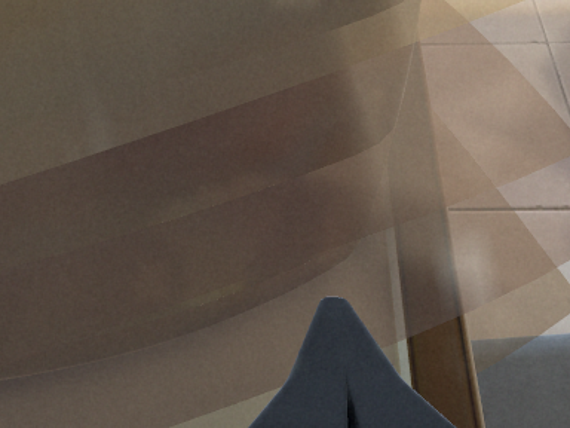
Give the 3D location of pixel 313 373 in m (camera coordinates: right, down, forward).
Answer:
(0.004, 0.021, 0.089)

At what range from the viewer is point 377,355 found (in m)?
0.094

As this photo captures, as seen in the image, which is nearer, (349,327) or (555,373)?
(349,327)

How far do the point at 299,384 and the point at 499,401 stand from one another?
0.702m

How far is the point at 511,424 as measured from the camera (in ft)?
2.329

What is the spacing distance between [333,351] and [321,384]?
1.0 cm

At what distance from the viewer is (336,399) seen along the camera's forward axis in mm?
82

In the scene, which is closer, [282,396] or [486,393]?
[282,396]

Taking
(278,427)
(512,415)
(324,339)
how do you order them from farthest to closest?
(512,415) > (324,339) > (278,427)

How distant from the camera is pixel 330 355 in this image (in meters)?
0.094

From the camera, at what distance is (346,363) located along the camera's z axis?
92 millimetres

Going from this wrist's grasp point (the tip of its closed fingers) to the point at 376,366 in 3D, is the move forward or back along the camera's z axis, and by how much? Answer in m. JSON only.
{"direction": "back", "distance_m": 0.033}

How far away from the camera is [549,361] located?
2.455 feet

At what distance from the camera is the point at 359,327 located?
10.5cm

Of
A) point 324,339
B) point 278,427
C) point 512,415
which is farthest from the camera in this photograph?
point 512,415

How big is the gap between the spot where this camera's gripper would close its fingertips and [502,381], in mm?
675

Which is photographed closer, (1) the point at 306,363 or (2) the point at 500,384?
(1) the point at 306,363

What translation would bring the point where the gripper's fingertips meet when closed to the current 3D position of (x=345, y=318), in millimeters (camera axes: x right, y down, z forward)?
(1, -3, -16)

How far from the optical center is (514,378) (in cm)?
73.8

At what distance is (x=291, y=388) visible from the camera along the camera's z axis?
0.278 feet

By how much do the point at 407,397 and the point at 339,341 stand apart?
0.019m

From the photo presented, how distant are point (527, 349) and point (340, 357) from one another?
0.729 m

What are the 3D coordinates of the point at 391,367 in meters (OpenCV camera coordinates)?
(0.014, 0.021, 0.091)

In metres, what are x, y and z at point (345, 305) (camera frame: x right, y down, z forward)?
(0.010, 0.016, 0.115)
